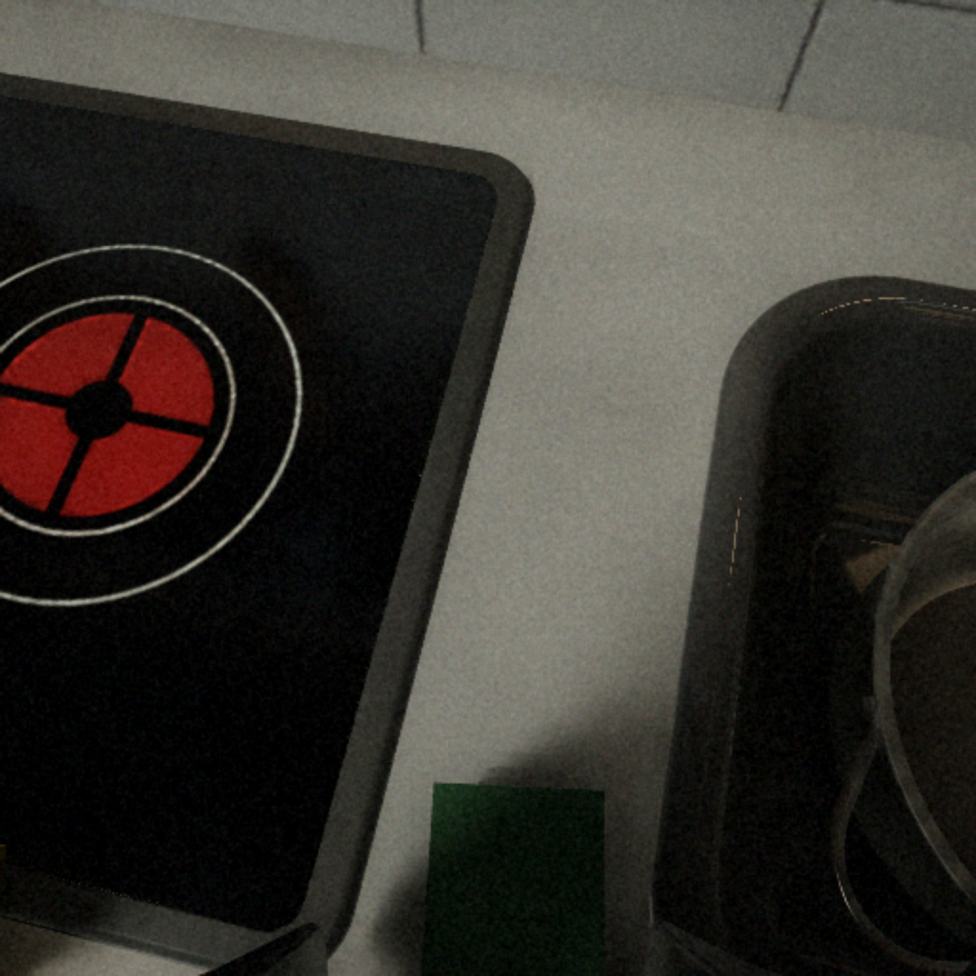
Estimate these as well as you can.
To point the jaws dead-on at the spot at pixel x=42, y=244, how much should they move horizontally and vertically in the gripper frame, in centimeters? To line the gripper up with the spot at pixel x=42, y=244 in its own frame, it should move 10.9 centimetres to the left and 9.4 centimetres up.
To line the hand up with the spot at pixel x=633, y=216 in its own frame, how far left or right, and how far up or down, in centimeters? It's 3.8 centimetres to the right and 9.9 centimetres up.
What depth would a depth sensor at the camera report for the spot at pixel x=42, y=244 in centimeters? Its depth is about 21.9 centimetres.
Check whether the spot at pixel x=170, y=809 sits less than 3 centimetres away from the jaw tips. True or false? False.
